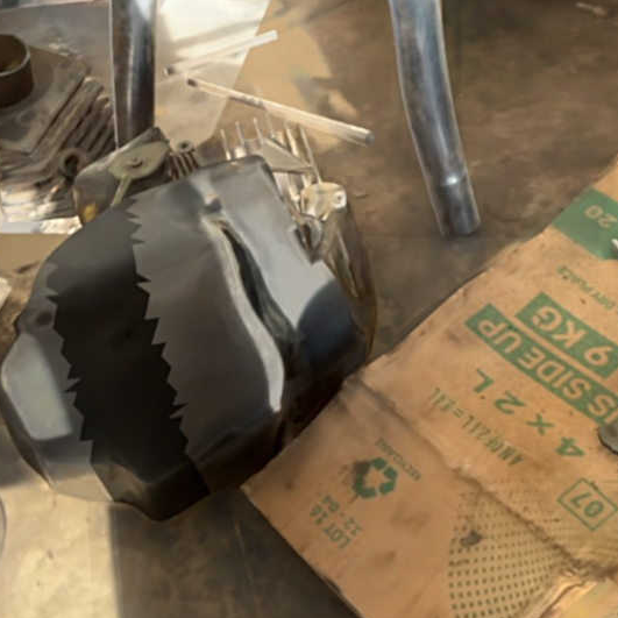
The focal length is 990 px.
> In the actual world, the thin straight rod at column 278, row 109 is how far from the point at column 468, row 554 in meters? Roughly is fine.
0.53m.
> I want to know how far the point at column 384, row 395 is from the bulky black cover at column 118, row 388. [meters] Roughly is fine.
0.22m.
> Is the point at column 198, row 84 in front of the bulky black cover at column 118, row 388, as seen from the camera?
No.
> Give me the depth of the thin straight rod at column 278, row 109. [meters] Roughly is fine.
1.06m.
